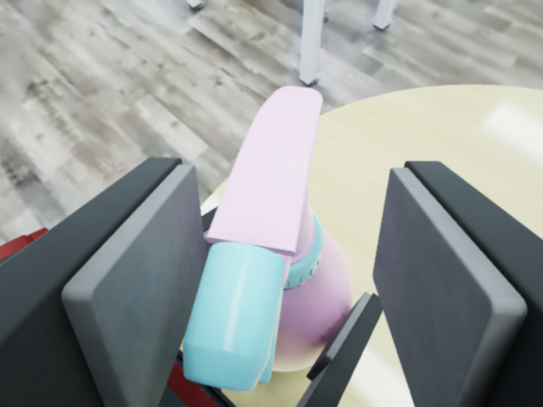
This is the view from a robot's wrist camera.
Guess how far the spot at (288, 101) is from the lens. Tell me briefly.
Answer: The spot at (288, 101) sits about 8 cm away.
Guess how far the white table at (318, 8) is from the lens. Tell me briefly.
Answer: The white table at (318, 8) sits about 103 cm away.
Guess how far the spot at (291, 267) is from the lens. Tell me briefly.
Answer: The spot at (291, 267) sits about 10 cm away.
